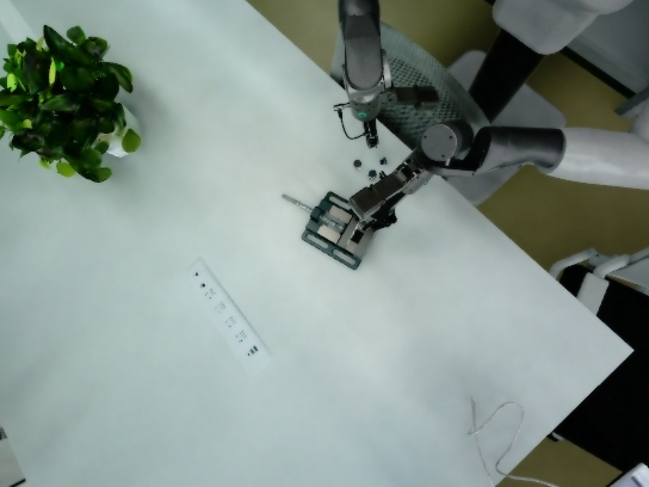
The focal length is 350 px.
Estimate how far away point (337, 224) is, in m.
0.80
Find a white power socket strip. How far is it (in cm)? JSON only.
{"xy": [243, 345], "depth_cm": 80.9}
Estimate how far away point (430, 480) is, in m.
0.69
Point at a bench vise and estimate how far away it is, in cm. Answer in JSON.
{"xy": [338, 242], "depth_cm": 78.8}
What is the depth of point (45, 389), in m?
0.86
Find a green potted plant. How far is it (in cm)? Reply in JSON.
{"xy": [24, 76], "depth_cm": 74.6}
